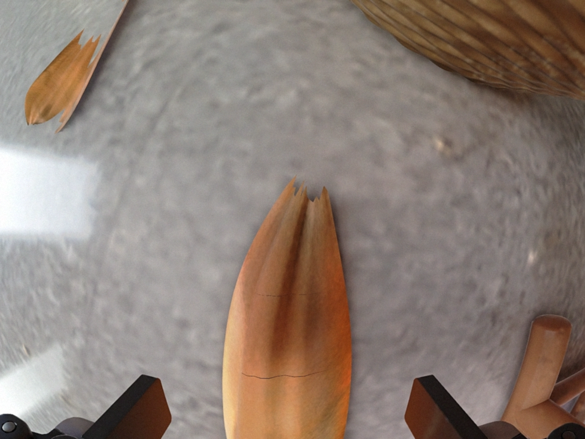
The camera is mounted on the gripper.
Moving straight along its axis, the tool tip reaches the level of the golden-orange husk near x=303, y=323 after 1.5 inches.
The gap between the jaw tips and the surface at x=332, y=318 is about 2.0 inches.
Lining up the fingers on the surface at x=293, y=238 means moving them 0.1 inches to the right and 2.2 inches up.
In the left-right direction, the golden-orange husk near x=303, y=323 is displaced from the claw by 0.3 inches to the right.
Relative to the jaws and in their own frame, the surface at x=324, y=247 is 0.7 inches to the right, 2.0 inches up and 1.6 inches forward.
